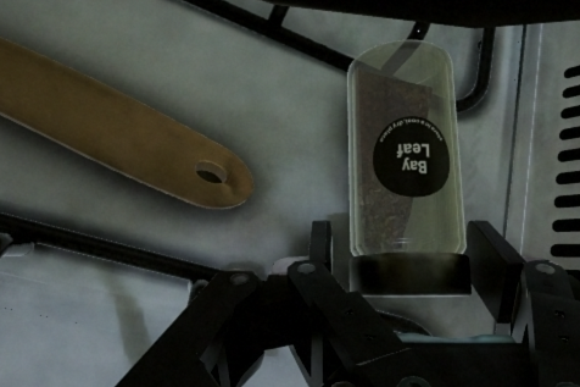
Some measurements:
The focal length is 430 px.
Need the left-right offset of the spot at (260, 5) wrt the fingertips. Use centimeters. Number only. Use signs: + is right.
-6.0
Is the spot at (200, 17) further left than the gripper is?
Yes
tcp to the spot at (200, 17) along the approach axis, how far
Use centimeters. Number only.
3.5
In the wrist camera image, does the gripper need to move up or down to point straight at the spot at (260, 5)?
up
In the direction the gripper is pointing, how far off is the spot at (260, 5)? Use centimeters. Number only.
8.1
